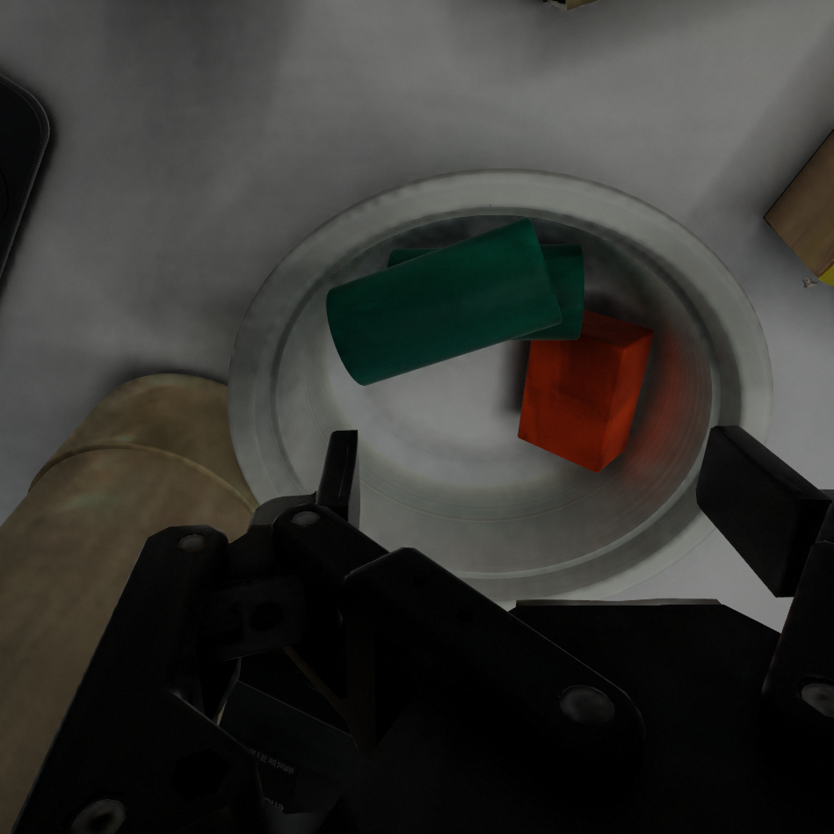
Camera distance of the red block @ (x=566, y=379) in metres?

0.219m

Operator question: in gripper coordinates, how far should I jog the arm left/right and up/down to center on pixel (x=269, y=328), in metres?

Left by 0.067m, up by 0.024m

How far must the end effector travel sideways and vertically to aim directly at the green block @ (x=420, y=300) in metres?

Left by 0.025m, up by 0.033m

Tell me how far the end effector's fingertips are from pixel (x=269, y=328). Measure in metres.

0.074m

